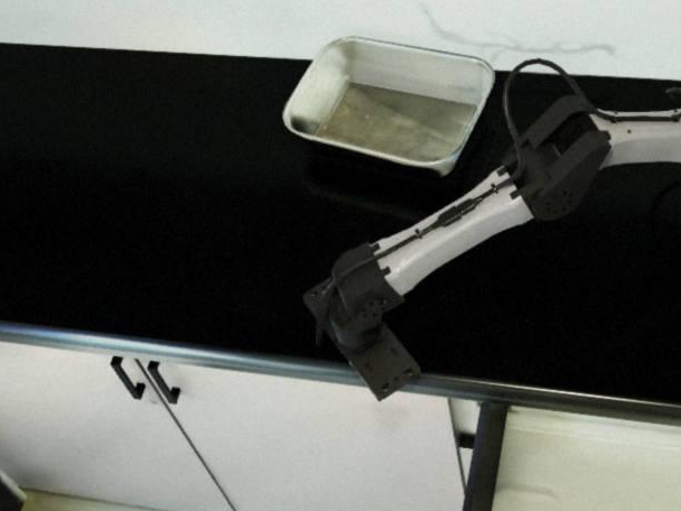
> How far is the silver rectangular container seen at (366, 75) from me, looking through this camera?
Its depth is about 1.72 m.
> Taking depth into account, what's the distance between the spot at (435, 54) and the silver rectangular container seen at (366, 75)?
Roughly 0.13 m.
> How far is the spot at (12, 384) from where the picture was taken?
1.82 m.
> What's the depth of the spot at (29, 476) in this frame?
Roughly 2.22 m from the viewpoint.
